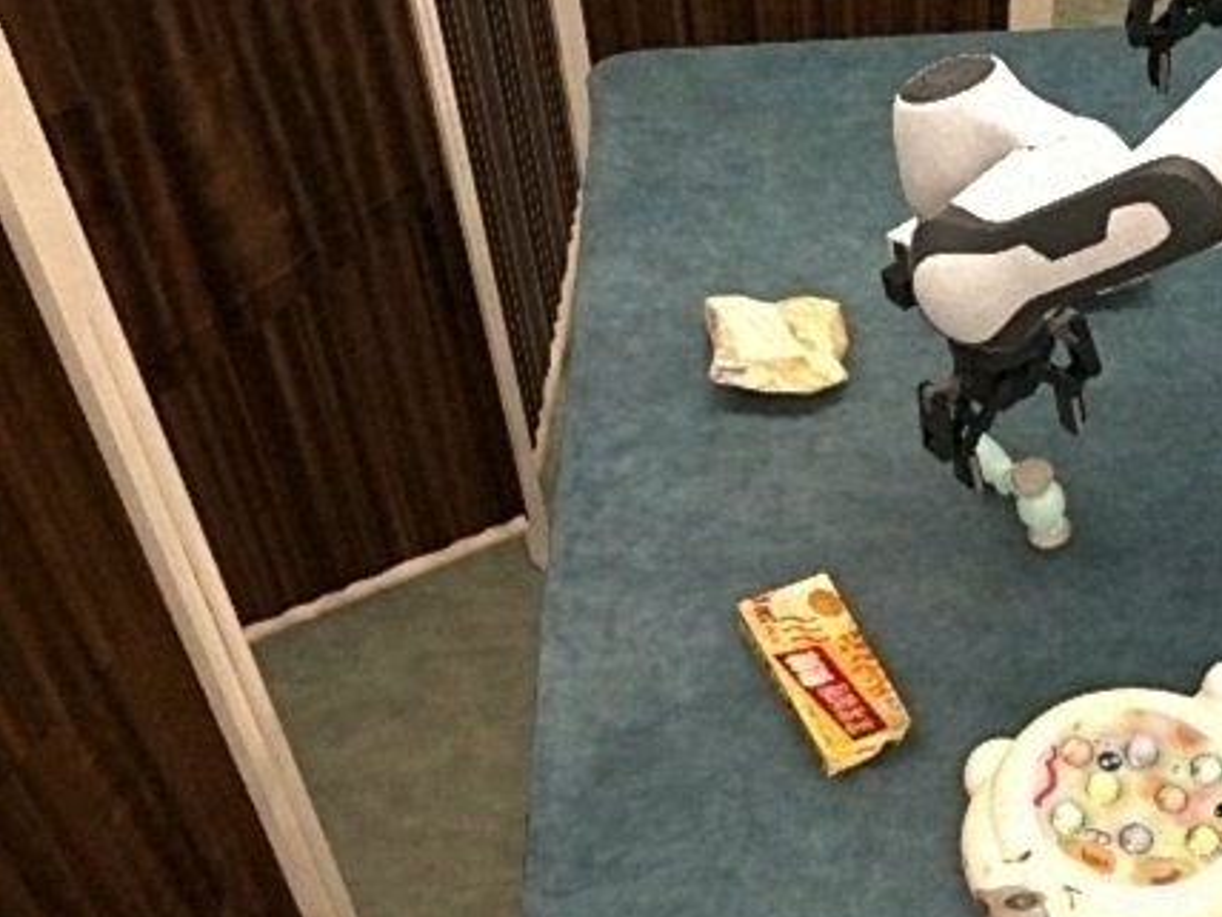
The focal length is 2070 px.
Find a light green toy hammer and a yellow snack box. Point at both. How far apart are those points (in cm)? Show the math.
Light green toy hammer: pixel (1043, 529), depth ≈ 159.9 cm
Yellow snack box: pixel (835, 721), depth ≈ 147.2 cm
Difference in the image plane ≈ 19.9 cm
Depth difference = 159.9 − 147.2 = 12.7 cm
Distance = √(difference in the image plane² + depth difference²) = √(19.9² + 12.7²) = 23.6 cm
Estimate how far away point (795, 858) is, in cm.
142.3
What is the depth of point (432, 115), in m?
2.01
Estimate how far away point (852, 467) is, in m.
1.68
